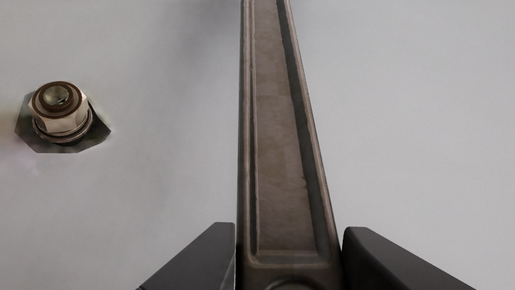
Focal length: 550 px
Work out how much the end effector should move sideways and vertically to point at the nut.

left 58 millimetres and up 9 millimetres

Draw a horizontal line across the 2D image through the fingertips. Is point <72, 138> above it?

yes

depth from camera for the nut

173 millimetres

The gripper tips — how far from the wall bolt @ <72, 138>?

95 millimetres

